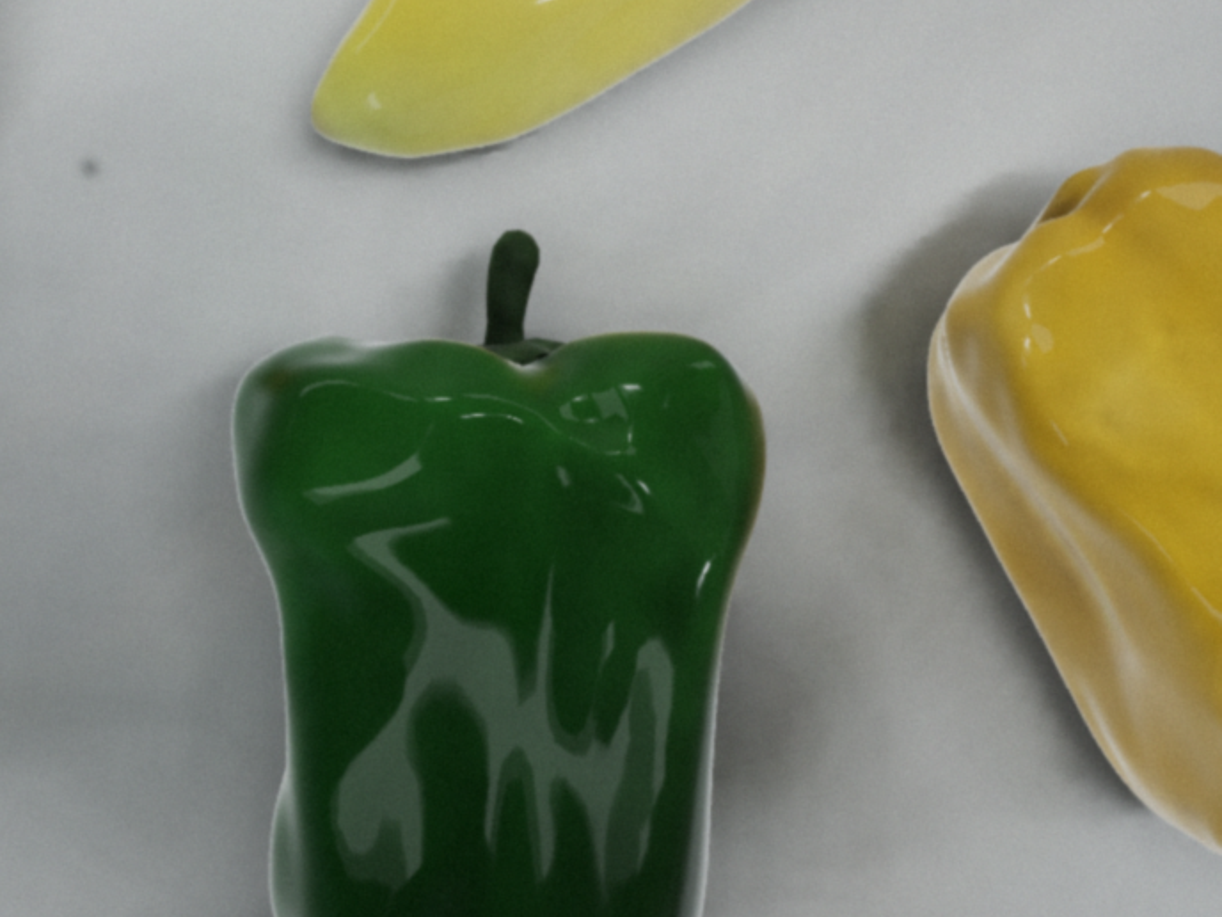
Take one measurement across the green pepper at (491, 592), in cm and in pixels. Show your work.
Real span: about 5.6 cm
Edge pixels: (275, 592), (733, 592)
Span in pixels = 733 - 275 = 458 px
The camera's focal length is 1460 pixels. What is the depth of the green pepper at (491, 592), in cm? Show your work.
Depth = focal length * real span / span in pixels = 1460 * 5.6 / 458 = 17.9 cm
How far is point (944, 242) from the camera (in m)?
0.23
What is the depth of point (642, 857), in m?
0.17
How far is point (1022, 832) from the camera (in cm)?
22.5
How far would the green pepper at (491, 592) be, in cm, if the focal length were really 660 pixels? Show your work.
Depth = focal length * real span / span in pixels = 660 * 5.6 / 458 = 8.1 cm
